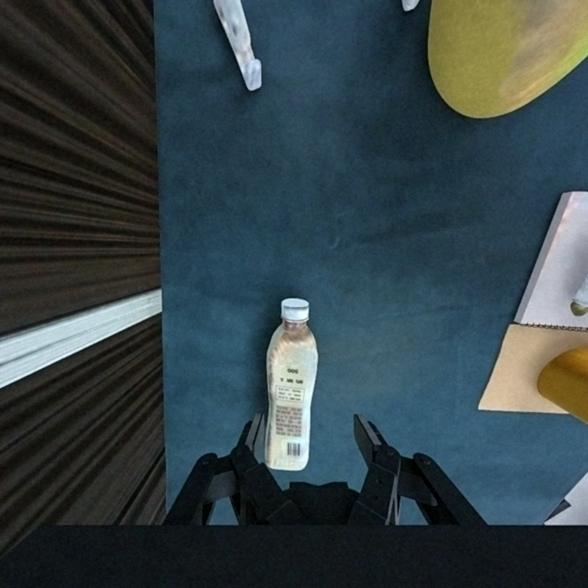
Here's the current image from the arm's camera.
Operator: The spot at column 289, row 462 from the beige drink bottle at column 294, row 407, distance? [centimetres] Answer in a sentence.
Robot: A string stretched from the spot at column 289, row 462 to the beige drink bottle at column 294, row 407 would measure 8.4 cm.
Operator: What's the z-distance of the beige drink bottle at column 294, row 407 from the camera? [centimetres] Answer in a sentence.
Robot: The camera sees the beige drink bottle at column 294, row 407 at a depth of 20.3 cm.
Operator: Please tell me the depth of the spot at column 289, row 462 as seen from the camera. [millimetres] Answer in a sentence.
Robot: The range from the camera to the spot at column 289, row 462 is 223 mm.
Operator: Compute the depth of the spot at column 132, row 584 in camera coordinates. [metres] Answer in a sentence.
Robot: The estimated depth of the spot at column 132, row 584 from the camera is 0.017 m.
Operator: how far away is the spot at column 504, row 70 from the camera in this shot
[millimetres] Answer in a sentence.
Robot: The distance between the lens and the spot at column 504, row 70 is 119 mm.
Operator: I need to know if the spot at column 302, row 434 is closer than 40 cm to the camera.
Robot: Yes
